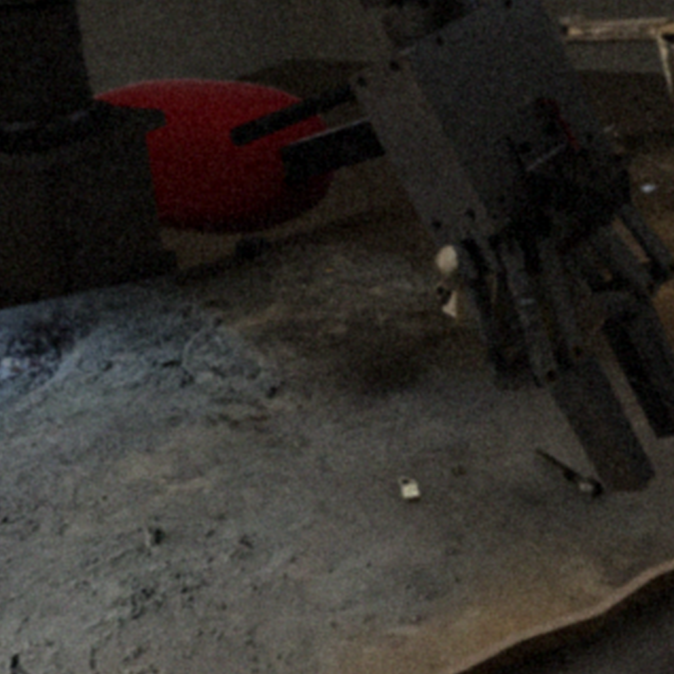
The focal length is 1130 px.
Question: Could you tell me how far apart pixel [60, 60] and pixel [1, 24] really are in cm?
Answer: The direct distance between pixel [60, 60] and pixel [1, 24] works out to 5.9 cm.

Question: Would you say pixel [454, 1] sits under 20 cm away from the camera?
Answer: no

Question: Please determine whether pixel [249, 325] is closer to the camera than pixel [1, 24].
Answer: yes

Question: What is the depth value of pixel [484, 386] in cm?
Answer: Seen from the camera, pixel [484, 386] lies at a depth of 69.8 cm.

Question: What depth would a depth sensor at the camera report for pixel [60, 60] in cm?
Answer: The distance between the lens and pixel [60, 60] is 101.2 cm.

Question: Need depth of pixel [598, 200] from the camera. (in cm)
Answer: The picture puts pixel [598, 200] at a depth of 43.4 cm.

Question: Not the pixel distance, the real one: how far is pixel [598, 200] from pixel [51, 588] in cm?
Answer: Between pixel [598, 200] and pixel [51, 588], the distance is 31.8 cm.

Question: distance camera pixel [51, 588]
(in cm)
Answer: Seen from the camera, pixel [51, 588] lies at a depth of 55.4 cm.

